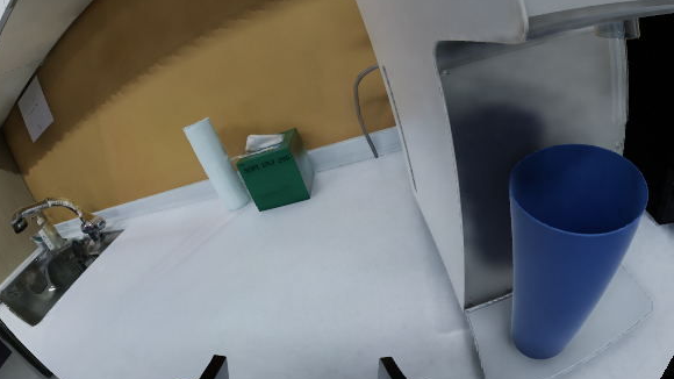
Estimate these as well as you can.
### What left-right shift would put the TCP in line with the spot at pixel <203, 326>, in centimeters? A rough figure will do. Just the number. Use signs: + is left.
14

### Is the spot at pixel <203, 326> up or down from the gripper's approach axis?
down

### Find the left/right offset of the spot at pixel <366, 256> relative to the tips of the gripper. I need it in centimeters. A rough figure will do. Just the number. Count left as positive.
-9

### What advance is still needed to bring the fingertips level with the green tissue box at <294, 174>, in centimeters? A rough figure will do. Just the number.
39

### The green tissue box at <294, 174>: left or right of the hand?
left

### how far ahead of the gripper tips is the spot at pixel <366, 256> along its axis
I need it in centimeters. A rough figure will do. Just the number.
22

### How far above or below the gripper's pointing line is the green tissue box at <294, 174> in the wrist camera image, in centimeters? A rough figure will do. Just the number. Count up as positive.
14

